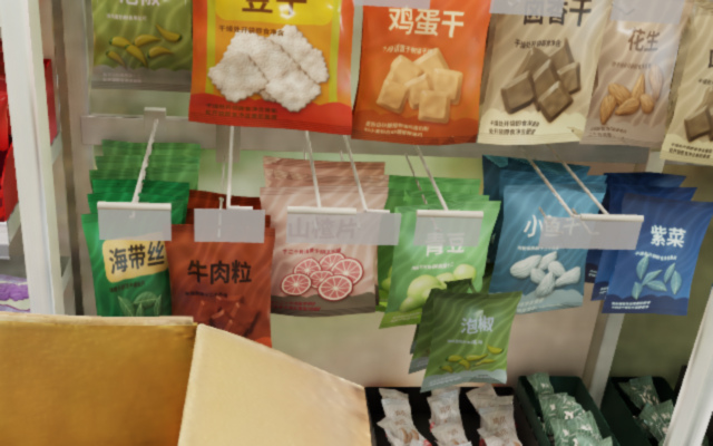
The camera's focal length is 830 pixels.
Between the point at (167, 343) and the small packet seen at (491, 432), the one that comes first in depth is the point at (167, 343).
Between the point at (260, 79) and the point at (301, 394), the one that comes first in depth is the point at (301, 394).
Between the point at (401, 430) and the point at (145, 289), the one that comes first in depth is the point at (145, 289).
